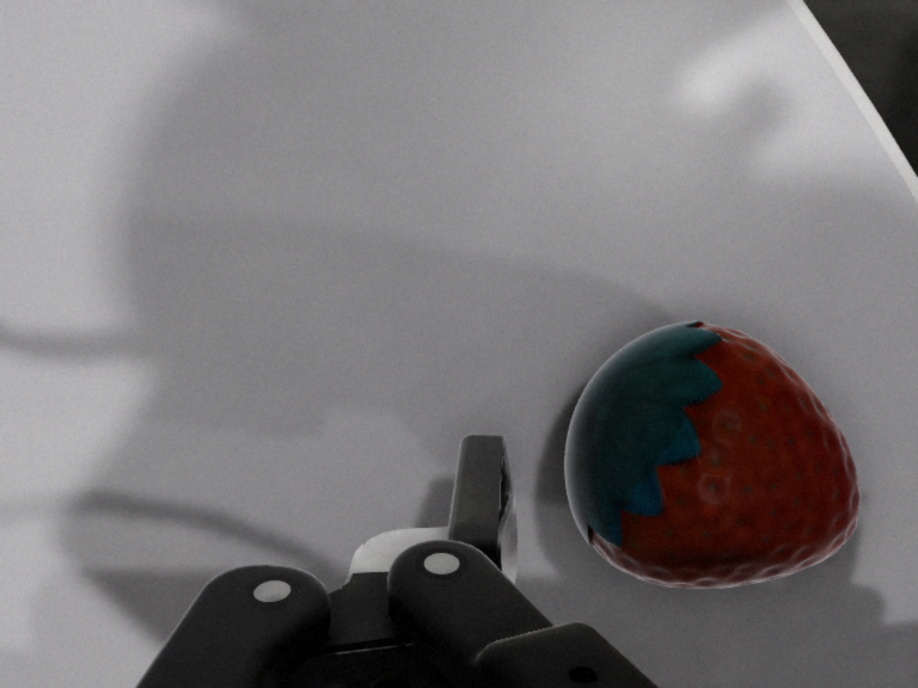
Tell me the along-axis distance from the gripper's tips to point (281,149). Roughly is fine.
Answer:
1 inch.
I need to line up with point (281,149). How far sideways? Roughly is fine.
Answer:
Left by 3 inches.
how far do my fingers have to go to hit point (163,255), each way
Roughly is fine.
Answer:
Left by 4 inches / up by 1 inch / forward by 1 inch.
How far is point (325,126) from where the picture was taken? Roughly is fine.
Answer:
7 inches.
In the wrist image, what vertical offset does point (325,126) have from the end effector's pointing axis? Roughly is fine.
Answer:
Up by 2 inches.
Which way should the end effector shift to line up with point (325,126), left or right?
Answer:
Left.
